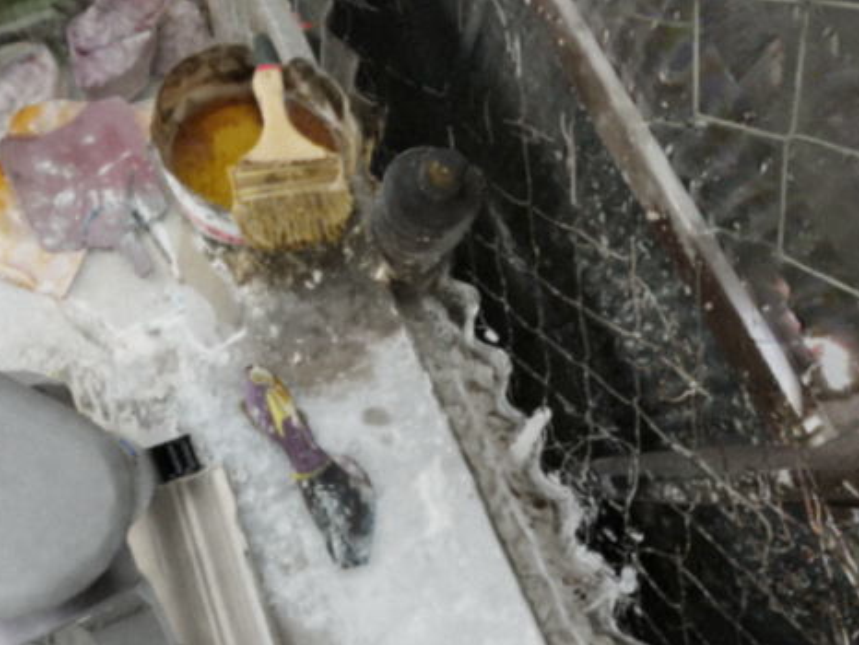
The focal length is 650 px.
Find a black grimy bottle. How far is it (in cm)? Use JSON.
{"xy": [406, 216], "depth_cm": 47.4}
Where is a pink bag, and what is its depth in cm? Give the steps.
Location: (118, 46)
Endpoints: (66, 29), (154, 50)
Span in pixels = sqrt((154 - 66)**2 + (50 - 29)**2) = 90 px
True span ~ 16.3 cm
Distance from the camera = focal length * true span / span in pixels = 650 * 16.3 / 90 = 117.7 cm
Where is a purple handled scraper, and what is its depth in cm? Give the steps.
Location: (334, 509)
Endpoints: (263, 364), (369, 554)
Span in pixels = sqrt((369 - 263)**2 + (554 - 364)**2) = 218 px
True span ~ 16.7 cm
Distance from the camera = focal length * true span / span in pixels = 650 * 16.7 / 218 = 49.8 cm
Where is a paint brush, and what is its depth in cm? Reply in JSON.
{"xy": [301, 188], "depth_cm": 49.5}
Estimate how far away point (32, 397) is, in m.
0.200
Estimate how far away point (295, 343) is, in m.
0.547
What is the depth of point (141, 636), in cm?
31.2
